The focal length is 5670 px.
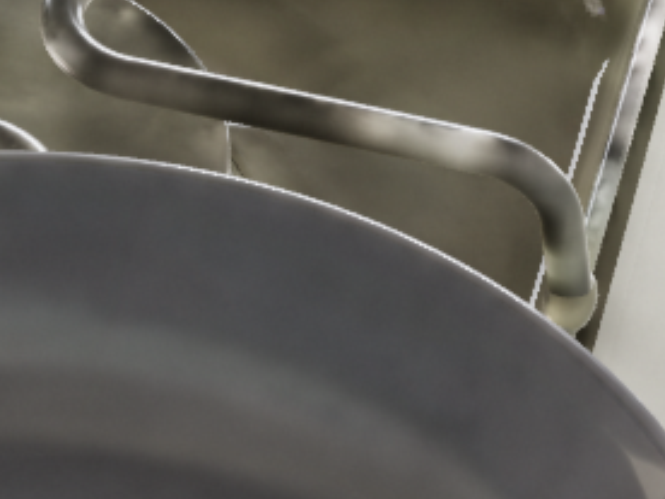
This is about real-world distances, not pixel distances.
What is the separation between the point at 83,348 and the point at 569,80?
0.576 feet

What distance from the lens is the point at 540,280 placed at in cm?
94.6

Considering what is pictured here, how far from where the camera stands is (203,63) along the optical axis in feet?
3.211

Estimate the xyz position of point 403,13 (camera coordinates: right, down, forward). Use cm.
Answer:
(1.2, -4.1, 99.2)

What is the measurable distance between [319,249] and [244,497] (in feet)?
0.127

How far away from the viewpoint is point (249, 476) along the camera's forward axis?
82.8cm

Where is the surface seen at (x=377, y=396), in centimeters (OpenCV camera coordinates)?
(0.6, 2.1, 82.2)

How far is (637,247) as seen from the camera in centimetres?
92.5

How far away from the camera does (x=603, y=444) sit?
0.797 meters

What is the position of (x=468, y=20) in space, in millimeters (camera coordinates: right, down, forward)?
(24, -40, 992)

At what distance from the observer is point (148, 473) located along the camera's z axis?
829 mm

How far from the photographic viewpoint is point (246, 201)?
0.818 metres

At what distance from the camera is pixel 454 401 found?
815 millimetres

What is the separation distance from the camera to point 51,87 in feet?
3.043
